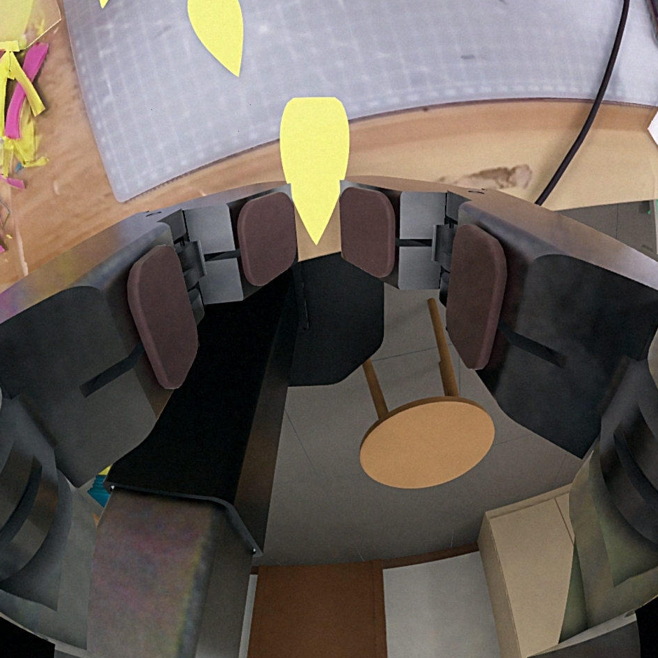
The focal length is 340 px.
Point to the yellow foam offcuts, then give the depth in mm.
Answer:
(40, 106), 118 mm

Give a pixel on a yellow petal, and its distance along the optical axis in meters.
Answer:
(323, 158), 0.117 meters

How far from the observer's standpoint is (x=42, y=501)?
0.031 m

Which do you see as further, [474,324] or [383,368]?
[383,368]

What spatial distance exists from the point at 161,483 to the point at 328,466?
4.274 feet

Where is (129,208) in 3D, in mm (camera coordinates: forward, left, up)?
(164, 116, 70)

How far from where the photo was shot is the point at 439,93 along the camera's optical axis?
0.432 feet

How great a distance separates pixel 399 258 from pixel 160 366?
0.252 ft

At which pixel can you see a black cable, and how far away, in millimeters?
(553, 183), 145 millimeters

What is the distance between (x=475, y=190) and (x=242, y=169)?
0.118 m

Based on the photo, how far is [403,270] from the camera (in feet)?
0.351

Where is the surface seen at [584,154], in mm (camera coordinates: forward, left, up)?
(141, -151, 102)

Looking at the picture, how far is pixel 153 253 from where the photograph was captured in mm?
61

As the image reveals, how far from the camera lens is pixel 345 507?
65.43 inches

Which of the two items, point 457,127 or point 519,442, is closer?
point 457,127

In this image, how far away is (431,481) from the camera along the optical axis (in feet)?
2.549

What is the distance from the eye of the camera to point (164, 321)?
6.4 cm

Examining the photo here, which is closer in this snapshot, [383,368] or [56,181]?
[56,181]

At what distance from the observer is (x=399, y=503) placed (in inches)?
64.67

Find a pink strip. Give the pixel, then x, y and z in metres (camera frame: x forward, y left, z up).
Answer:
(13, 106), at (0.113, 0.201, 0.142)

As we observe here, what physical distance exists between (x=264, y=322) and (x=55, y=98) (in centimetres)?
39.1
